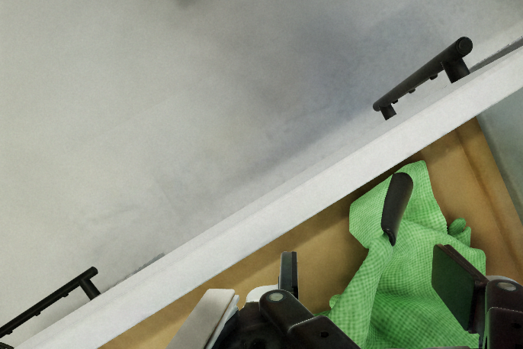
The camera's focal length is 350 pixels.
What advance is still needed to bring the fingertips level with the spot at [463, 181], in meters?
0.048
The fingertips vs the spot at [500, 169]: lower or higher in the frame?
lower
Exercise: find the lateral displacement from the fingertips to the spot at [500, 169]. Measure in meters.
right 0.082
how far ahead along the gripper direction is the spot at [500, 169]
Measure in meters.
0.039
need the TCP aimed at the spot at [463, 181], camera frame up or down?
up
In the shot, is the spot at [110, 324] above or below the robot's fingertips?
below
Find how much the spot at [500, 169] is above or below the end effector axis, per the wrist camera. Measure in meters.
up 0.037
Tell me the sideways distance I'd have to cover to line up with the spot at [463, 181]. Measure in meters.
right 0.067
